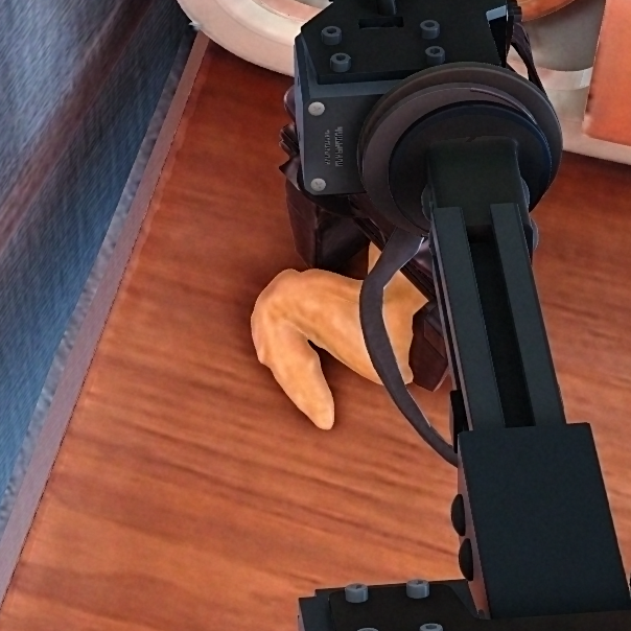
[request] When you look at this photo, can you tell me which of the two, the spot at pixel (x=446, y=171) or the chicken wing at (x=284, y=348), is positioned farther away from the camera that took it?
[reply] The chicken wing at (x=284, y=348) sits farther back.
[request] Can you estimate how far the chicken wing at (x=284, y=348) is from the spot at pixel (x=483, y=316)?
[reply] 266 millimetres or so.
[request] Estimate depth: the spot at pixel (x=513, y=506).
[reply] Close to 651 millimetres.
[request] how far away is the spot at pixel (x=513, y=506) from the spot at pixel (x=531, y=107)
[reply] Approximately 147 millimetres.
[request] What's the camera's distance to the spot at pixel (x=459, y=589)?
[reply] Close to 635 millimetres.
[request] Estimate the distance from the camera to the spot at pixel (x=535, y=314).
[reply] About 709 millimetres from the camera.
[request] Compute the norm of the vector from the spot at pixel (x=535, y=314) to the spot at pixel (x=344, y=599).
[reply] 108 millimetres
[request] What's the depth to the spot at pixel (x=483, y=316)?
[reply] The depth is 710 millimetres.
